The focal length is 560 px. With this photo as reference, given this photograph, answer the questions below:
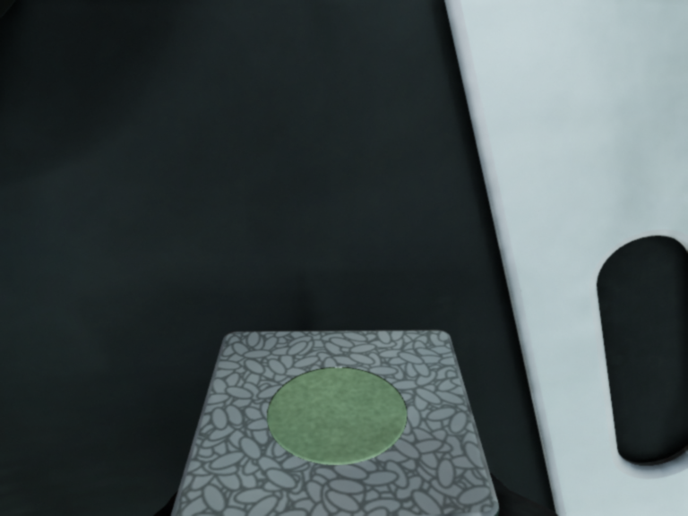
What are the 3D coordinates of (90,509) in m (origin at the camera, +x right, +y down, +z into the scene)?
(-0.085, 0.084, 0.188)

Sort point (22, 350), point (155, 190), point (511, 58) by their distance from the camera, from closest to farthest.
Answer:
1. point (511, 58)
2. point (155, 190)
3. point (22, 350)

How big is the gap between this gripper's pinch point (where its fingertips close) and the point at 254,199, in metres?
0.07

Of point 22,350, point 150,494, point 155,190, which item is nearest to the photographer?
point 155,190

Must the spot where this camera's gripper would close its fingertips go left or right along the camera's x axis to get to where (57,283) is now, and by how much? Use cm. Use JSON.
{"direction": "left", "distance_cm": 7.3}

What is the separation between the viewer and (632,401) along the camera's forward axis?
0.16 meters

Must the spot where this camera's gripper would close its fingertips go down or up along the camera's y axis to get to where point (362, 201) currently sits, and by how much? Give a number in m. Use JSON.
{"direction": "up", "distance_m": 0.051}

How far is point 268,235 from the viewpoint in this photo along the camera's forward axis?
13.9 cm

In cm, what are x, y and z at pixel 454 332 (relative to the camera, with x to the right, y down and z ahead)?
(3.0, 2.0, 15.3)

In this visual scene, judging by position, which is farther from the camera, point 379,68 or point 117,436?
point 117,436

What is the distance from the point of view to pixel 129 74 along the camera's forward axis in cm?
12.1

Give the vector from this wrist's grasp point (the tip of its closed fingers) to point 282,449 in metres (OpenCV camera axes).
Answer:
(-0.007, -0.013, -0.020)

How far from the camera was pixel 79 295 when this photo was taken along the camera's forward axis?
0.486 ft

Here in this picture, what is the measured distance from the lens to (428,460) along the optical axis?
6.9 centimetres

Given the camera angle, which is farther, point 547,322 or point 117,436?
point 117,436

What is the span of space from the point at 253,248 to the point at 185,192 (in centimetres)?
2.1

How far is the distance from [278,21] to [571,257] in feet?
0.28

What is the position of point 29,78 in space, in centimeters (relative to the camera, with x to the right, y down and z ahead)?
(-6.8, -3.9, 12.2)

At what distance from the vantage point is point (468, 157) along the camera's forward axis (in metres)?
0.13

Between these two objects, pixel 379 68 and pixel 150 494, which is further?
pixel 150 494

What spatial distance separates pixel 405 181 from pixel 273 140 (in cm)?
3.2

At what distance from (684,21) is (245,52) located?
8.7 centimetres

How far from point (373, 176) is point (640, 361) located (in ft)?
0.30

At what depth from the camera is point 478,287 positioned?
0.15 m

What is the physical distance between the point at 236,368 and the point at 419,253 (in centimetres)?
6.9

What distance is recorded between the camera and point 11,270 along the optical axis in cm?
14.5

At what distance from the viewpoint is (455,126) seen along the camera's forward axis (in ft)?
0.41
